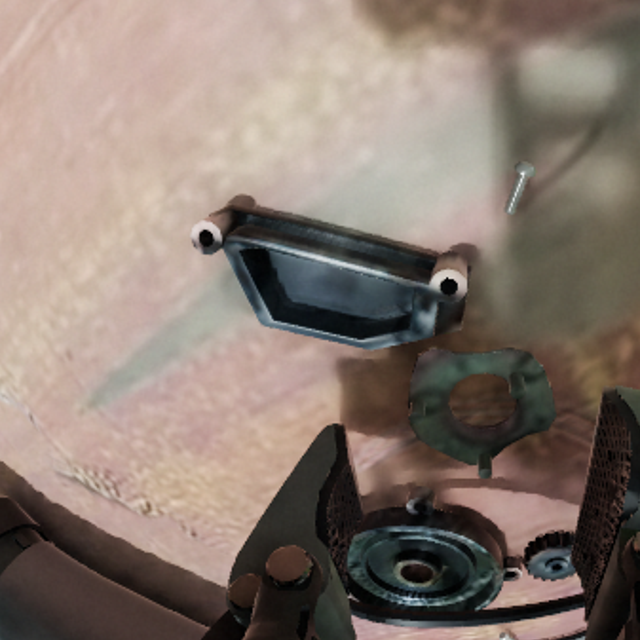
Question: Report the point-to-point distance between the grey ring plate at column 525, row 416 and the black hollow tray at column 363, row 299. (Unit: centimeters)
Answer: 5.3 cm

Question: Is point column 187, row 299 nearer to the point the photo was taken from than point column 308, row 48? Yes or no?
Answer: No

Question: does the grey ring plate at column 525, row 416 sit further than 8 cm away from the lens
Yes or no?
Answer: Yes

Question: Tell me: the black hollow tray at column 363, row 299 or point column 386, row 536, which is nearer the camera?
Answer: The black hollow tray at column 363, row 299

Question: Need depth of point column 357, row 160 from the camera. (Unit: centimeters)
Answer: 10.9 cm

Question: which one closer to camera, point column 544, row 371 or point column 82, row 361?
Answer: Point column 544, row 371

